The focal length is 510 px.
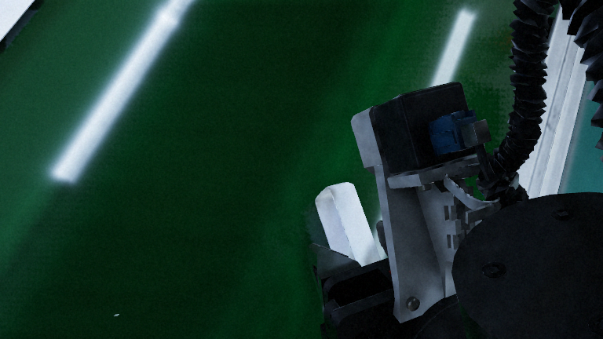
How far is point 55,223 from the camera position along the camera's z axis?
0.308m

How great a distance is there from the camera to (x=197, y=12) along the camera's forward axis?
372 mm

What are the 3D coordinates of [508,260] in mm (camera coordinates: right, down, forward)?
(50, 22, 123)

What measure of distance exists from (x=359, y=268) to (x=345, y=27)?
0.228 meters

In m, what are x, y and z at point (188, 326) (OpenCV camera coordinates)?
(-0.068, 0.094, 0.307)

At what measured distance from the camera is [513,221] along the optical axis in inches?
5.30

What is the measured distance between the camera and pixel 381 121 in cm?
20.5

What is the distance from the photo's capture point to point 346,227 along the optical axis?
1.005 ft

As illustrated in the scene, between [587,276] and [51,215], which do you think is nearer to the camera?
[587,276]

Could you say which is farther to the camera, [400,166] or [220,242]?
[220,242]

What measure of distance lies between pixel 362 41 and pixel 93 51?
7.71 inches

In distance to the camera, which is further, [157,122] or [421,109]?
[157,122]

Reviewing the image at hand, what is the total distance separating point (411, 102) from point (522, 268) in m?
0.085

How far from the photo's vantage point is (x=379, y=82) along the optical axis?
0.388 meters

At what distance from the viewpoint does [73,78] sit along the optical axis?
337 millimetres

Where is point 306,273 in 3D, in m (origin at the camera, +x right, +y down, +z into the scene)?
(0.003, 0.068, 0.332)

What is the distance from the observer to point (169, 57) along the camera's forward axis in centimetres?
35.6

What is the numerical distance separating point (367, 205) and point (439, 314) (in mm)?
153

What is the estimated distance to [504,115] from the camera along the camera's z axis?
15.93 inches

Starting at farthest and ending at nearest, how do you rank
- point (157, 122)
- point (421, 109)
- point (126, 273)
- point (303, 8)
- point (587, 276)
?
point (303, 8)
point (157, 122)
point (126, 273)
point (421, 109)
point (587, 276)

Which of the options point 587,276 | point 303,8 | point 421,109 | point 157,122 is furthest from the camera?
point 303,8

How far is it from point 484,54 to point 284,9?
0.169m

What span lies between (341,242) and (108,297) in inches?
5.88
